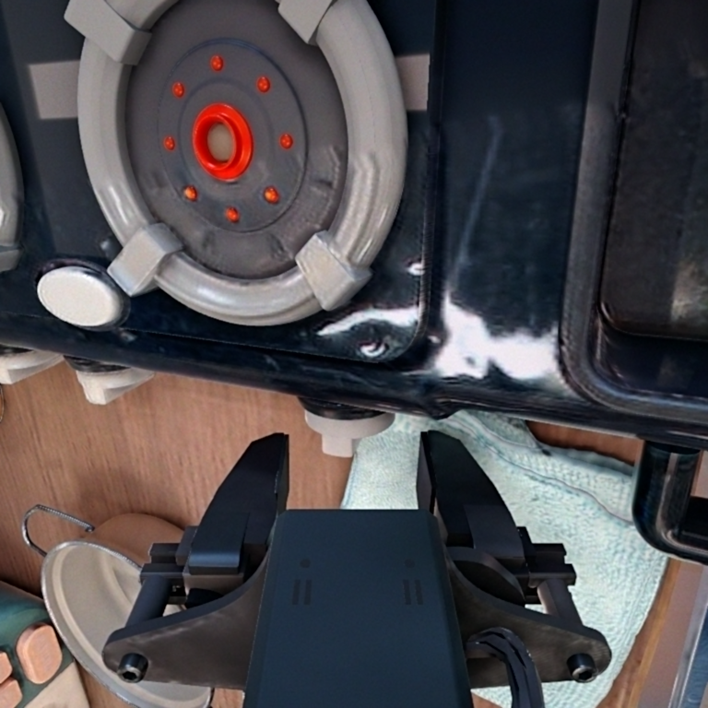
Along the viewing direction, how far away is the point at 199,56?
That's 4.5 in.

Distance of the point at 191,219 from the lens?
About 5.2 in.

does the point at 50,72 exceed 4.1 in in distance from the camera
yes

Where along the depth axis is the point at 328,296, counting from the camera?
The point at 328,296 sits about 4.5 in away.

Let me know whether the point at 374,339 is farther from the camera than 10 in.
no

From the camera, how far is the point at 660,444?
It's 4.5 in away.

